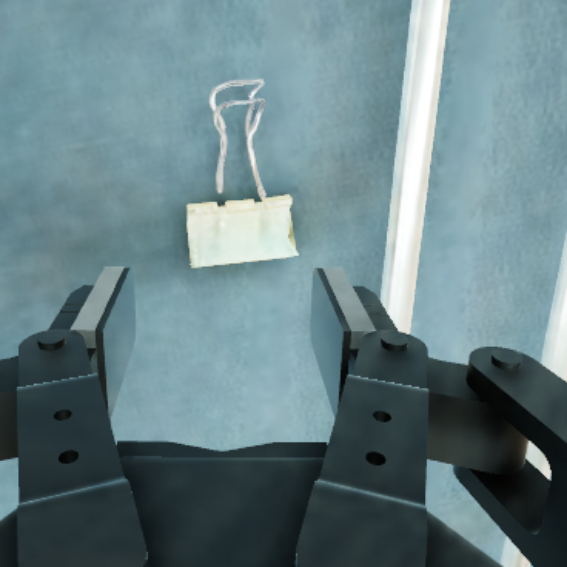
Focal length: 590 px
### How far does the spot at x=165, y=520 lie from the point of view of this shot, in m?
0.074 meters

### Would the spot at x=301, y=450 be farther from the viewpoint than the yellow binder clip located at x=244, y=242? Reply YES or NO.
NO

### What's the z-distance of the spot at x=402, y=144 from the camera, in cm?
16.3 centimeters

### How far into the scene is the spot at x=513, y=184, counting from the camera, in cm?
21.0 centimeters

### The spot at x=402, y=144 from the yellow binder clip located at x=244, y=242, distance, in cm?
5.6 centimeters

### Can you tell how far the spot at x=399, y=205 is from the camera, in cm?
16.9 centimeters

